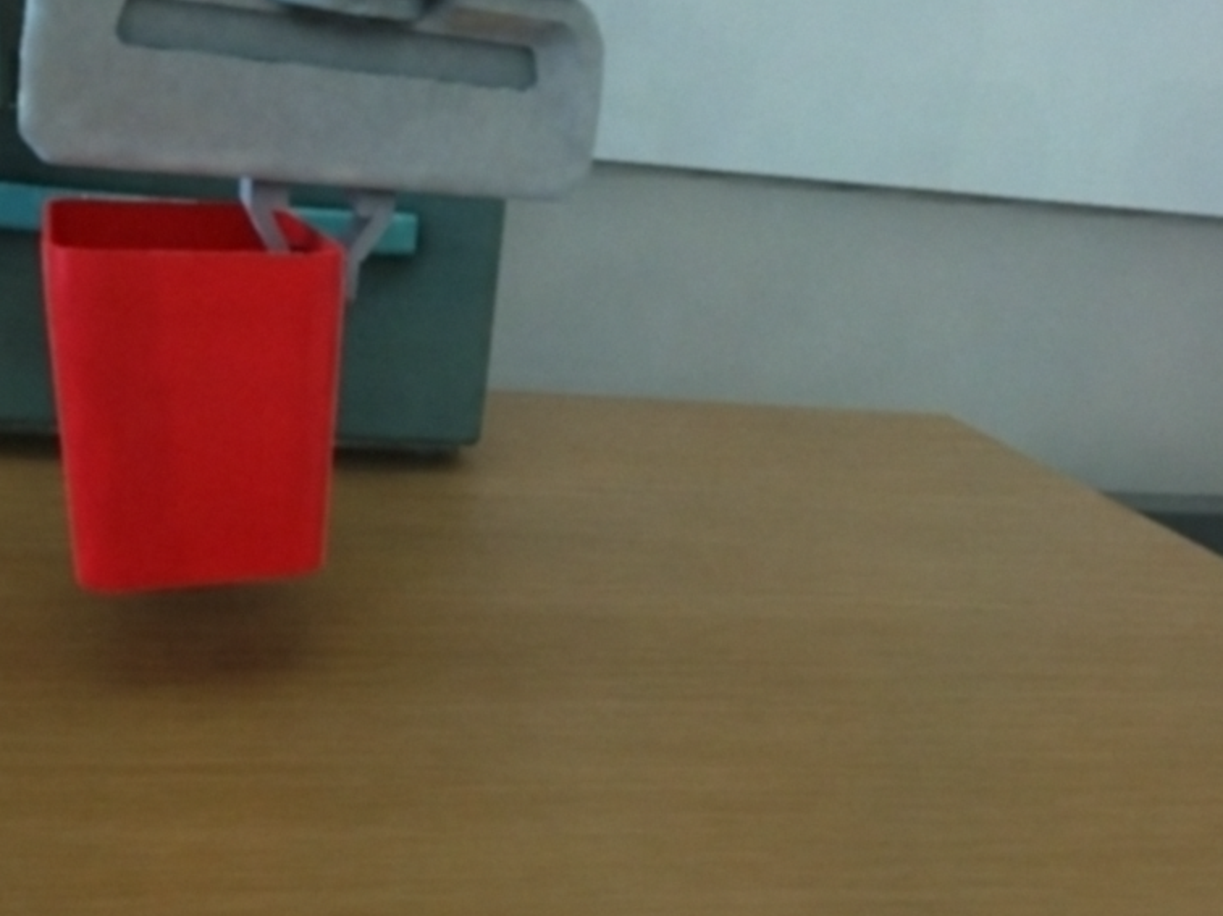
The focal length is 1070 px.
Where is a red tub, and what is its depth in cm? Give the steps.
Location: (252, 356)
Endpoints: (56, 394), (335, 394)
Apparent size = 335 - 56 = 279 px
Actual size: about 9.0 cm
Depth = focal length * actual size / apparent size = 1070 * 9.0 / 279 = 34.5 cm
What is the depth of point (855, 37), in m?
0.885
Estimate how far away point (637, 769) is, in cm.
38.6
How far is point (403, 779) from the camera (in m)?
0.367
